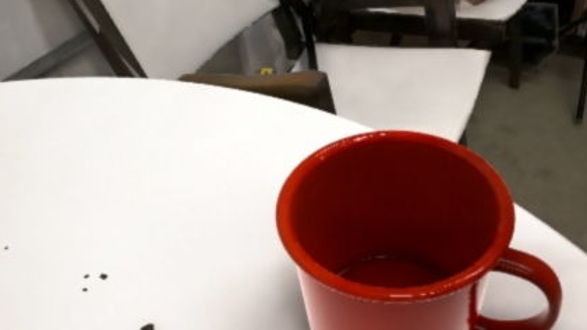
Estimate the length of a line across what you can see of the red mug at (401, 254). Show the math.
Actual span ≈ 8.8 cm
Edge pixels: (303, 296), (514, 207)
Span in pixels = sqrt((514 - 303)^2 + (296 - 207)^2) = 229 px
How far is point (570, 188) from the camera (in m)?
1.336
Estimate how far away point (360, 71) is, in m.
1.064
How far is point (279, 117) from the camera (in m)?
0.390
